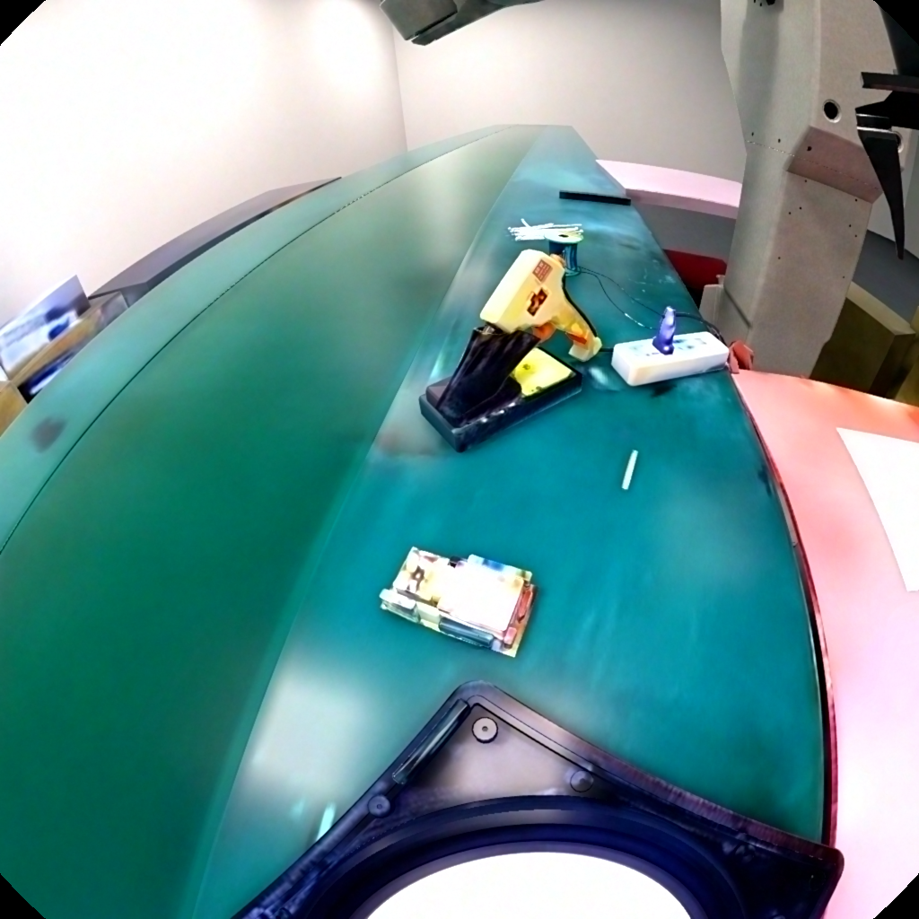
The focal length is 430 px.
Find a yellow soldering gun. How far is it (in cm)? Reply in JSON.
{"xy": [525, 297], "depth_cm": 31.8}
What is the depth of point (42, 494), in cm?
36.1
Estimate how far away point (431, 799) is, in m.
0.156
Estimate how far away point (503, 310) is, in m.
0.314
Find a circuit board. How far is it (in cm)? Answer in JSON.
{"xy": [480, 610], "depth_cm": 22.8}
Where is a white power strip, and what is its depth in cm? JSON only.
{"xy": [692, 349], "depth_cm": 38.8}
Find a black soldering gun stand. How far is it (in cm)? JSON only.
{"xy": [486, 389], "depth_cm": 33.7}
